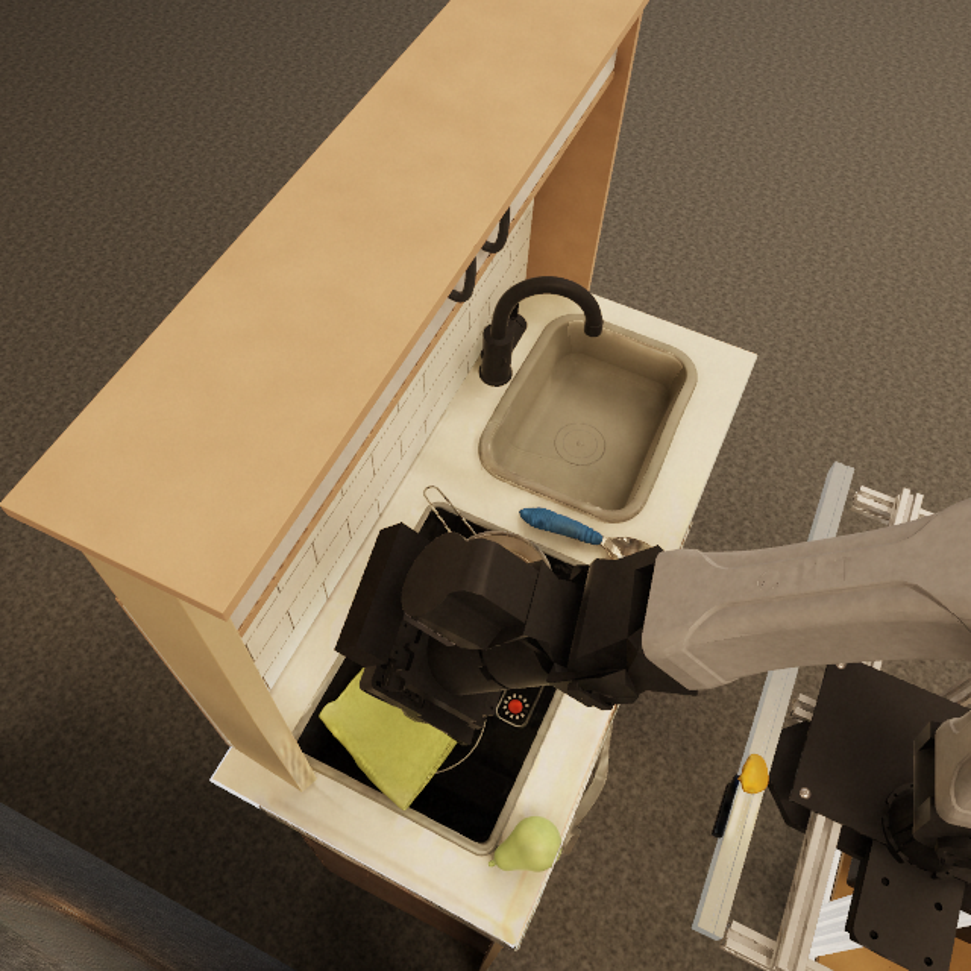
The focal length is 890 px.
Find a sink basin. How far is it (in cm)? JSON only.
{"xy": [603, 448], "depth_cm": 98.6}
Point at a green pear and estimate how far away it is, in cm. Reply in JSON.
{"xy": [542, 838], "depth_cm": 67.2}
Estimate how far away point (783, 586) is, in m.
0.429
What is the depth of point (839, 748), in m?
0.720
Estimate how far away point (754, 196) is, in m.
2.124
